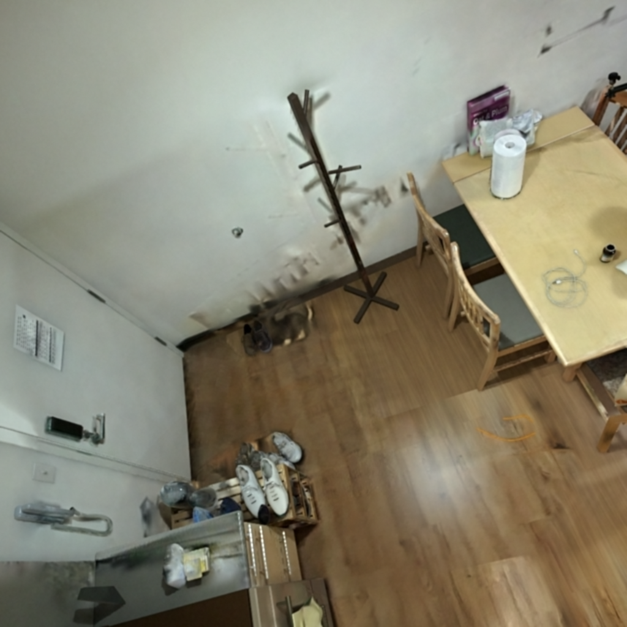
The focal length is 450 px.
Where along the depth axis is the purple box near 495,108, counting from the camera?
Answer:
Looks like 2.24 metres.
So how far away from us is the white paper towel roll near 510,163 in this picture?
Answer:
Roughly 2.05 metres from the viewpoint.
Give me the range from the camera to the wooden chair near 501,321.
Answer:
About 2.28 metres.
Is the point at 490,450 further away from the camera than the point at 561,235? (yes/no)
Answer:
Yes
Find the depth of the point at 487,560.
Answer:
I'd estimate 2.22 metres.
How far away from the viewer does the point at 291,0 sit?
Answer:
1.65 metres, roughly.
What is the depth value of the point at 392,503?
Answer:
Around 2.47 metres.
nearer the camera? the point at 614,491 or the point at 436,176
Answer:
The point at 614,491, by the look of it.
